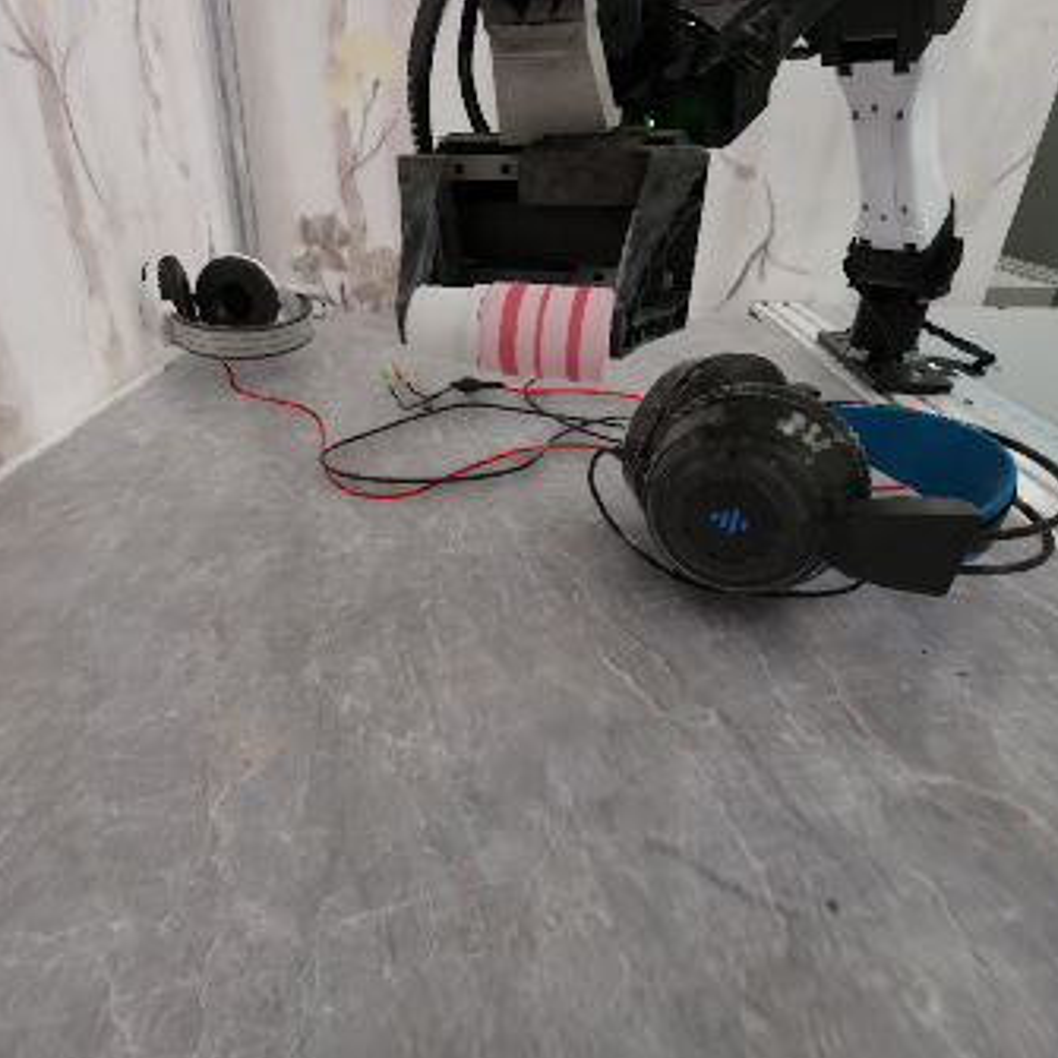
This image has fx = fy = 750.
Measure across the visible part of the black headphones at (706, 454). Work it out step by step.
Physical size ≈ 12.7 cm
Opposite edges: (669, 575), (739, 353)
Size in pixels = sqrt((739 - 669)^2 + (575 - 353)^2) = 233 px
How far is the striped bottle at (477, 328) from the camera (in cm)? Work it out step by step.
Physical size ≈ 7.3 cm
Opposite edges: (404, 325), (608, 336)
Size in pixels = sqrt((608 - 404)^2 + (336 - 325)^2) = 204 px
Distance from the camera = focal length * physical size / size in pixels = 750 * 7.3 / 204 = 26.8 cm
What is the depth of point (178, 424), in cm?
65.2
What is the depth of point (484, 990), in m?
0.226
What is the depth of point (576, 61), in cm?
25.7
